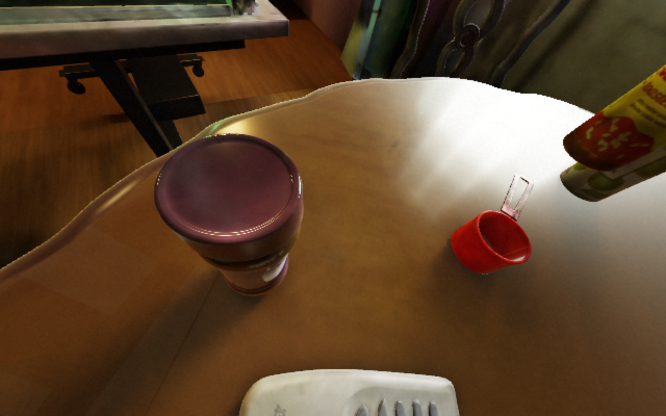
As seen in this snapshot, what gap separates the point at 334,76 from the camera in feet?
5.839

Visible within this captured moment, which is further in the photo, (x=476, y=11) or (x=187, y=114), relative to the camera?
(x=476, y=11)

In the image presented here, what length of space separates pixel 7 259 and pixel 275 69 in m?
1.726

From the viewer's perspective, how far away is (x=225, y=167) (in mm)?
79

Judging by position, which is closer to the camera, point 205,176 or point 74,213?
point 205,176

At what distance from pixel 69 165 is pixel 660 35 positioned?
7.542ft

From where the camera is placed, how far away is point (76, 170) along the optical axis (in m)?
0.989

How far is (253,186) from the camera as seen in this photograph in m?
0.077

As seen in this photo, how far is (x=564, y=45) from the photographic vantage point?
849mm

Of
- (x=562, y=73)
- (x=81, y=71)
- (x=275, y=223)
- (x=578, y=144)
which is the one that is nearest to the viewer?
(x=275, y=223)

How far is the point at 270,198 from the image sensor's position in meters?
0.076

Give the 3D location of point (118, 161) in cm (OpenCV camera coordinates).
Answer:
(-104.7, -22.6, 104.6)

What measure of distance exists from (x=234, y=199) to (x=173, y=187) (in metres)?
0.020

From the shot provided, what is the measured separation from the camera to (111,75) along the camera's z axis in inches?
14.94

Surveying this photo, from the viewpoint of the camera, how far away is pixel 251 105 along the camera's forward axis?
1420mm

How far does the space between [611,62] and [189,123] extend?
1.893m

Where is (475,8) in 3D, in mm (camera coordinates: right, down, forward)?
(699, -981, 1058)
